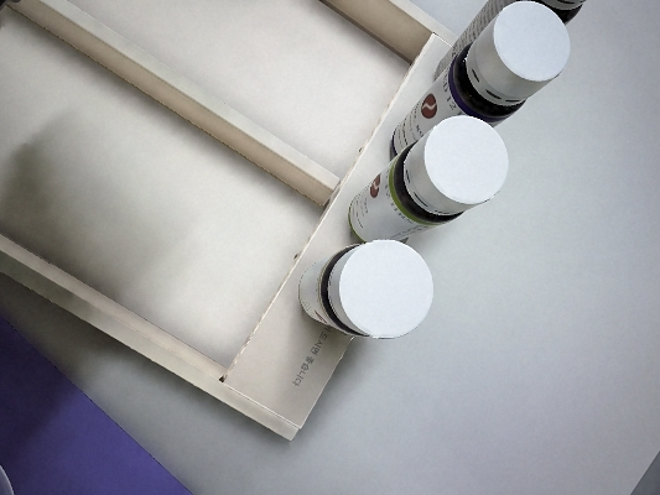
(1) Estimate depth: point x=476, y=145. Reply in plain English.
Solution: It's 9.7 centimeters away.
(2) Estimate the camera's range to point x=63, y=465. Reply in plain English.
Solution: I'd say 16.6 centimeters.
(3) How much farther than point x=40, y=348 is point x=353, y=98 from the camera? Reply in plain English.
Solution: Roughly 3.2 centimeters farther from the camera.
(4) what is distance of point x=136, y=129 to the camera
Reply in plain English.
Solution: Looks like 18.5 centimeters.
